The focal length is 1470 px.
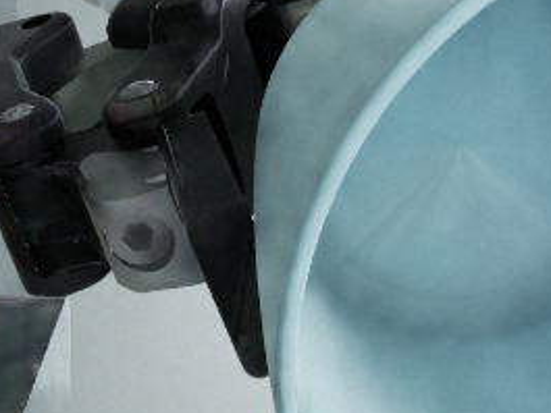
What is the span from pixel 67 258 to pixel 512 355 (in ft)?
0.208

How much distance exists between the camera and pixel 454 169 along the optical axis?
200mm

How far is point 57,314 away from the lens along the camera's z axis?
0.355 ft

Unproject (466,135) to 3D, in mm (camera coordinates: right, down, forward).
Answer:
(26, -10, 199)

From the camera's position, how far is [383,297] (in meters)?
0.202

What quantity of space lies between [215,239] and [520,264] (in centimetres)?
5.8

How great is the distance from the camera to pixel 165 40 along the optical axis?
216 mm

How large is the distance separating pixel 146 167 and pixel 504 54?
0.050 metres

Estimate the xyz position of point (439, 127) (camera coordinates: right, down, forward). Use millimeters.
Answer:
(22, -11, 198)

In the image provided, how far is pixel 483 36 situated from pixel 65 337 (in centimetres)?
9.9

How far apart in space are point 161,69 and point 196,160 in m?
0.030

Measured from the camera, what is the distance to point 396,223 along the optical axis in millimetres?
200

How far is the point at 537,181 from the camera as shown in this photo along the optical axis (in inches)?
7.95

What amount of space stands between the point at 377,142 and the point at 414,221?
1.2 centimetres

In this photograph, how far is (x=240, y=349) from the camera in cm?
16.9

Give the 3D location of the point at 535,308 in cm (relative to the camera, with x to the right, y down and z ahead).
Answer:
(3.6, 1.4, 20.5)

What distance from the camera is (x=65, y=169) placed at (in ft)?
0.659

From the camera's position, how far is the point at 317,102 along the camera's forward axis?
0.131m
